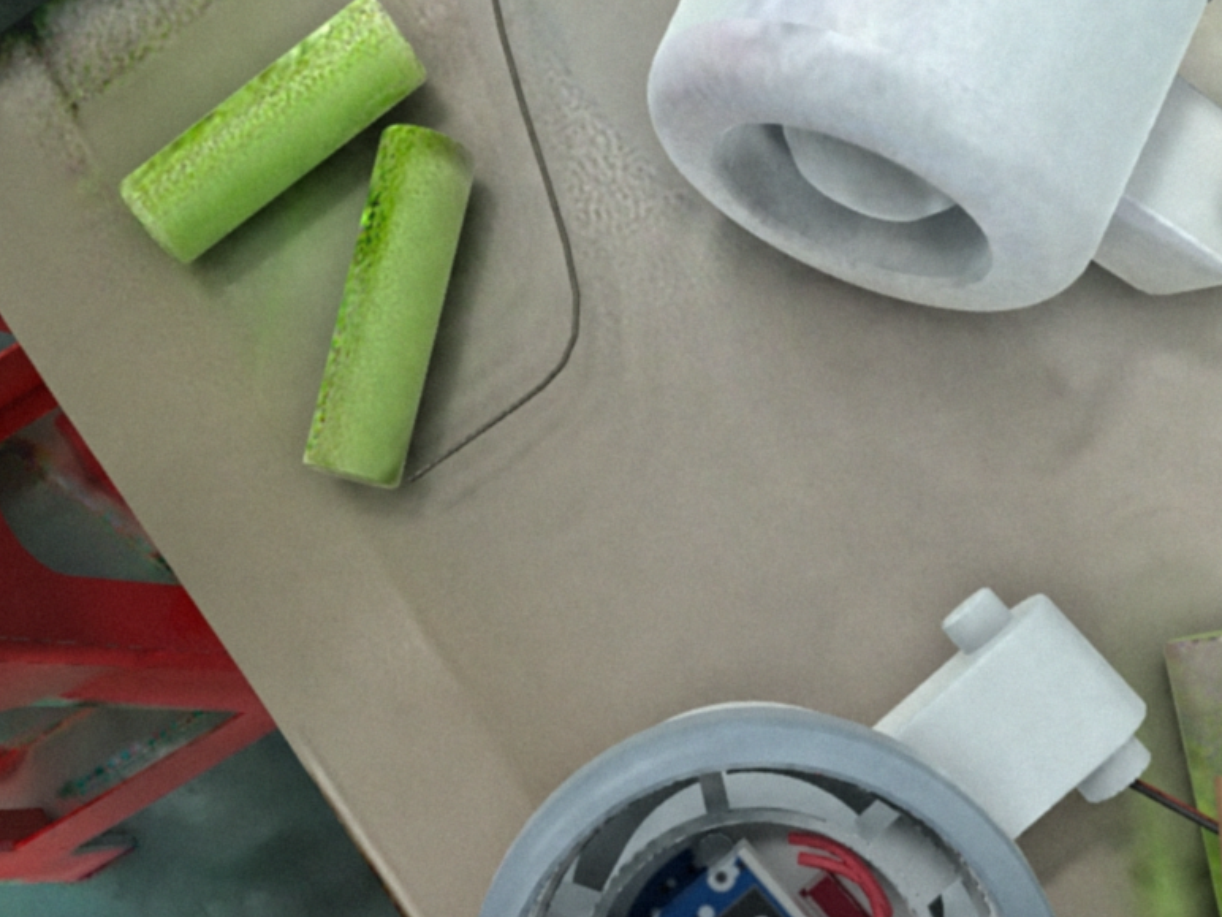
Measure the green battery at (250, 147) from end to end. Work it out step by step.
Actual size: about 4.7 cm
Edge pixels: (145, 229), (401, 31)
Size in the image = sqrt((401 - 145)^2 + (229 - 31)^2) = 324 px
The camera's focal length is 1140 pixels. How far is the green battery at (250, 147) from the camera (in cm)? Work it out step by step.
Distance = focal length * actual size / size in the image = 1140 * 4.7 / 324 = 16.5 cm
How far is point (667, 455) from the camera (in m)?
0.17
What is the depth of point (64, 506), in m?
0.94
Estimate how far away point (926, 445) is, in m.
0.17
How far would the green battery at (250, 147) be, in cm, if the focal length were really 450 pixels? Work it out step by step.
Distance = focal length * actual size / size in the image = 450 * 4.7 / 324 = 6.5 cm
